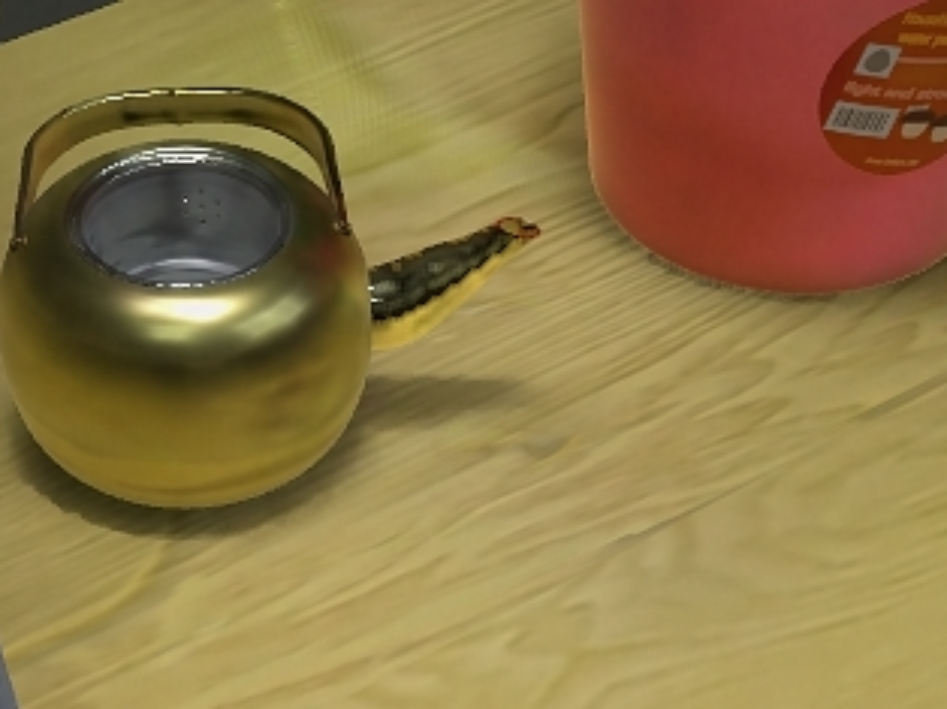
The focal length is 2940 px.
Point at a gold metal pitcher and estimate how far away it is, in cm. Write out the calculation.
Position in the image: (128, 432)
Edges: (124, 500), (318, 117)
Size in pixels = sqrt((318 - 124)**2 + (500 - 117)**2) = 429 px
Actual size ~ 15.6 cm
Distance = focal length * actual size / size in pixels = 2940 * 15.6 / 429 = 106.9 cm
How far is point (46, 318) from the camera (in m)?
0.985
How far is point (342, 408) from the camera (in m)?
1.016
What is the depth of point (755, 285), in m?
1.110
